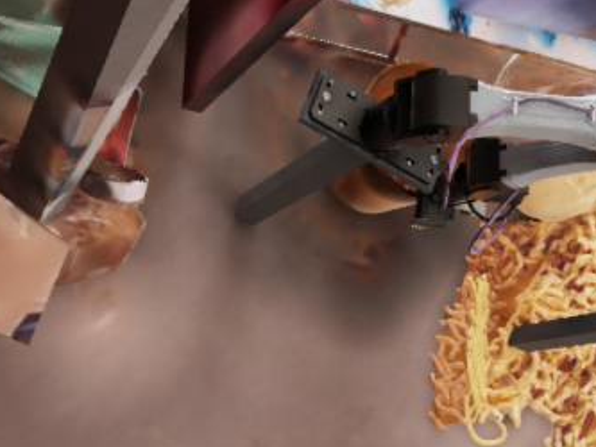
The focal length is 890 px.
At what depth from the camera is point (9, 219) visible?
1.11 meters

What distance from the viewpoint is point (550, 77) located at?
5.409 feet

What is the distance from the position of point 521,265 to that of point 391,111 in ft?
2.65

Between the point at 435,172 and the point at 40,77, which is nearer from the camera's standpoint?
the point at 435,172

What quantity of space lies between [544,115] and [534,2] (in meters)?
0.26

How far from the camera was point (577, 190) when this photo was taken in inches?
70.87

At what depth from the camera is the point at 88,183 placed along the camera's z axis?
1.40 metres

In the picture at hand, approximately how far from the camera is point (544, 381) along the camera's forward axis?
5.888 feet

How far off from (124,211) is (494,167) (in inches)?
23.36

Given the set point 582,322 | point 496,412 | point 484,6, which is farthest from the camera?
point 496,412

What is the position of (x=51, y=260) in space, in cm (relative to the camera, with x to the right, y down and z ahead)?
(-29.4, 4.5, 111.2)

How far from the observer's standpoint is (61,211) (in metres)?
1.43

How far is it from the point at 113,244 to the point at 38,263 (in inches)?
13.45

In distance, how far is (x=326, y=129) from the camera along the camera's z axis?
116.8 cm

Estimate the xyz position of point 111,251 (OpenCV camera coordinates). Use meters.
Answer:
(-0.290, 0.045, 1.445)

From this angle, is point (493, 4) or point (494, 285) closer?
point (493, 4)

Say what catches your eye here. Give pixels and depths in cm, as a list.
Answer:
- brown cardboard box (0,278): 108.9 cm

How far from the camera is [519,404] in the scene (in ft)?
5.84
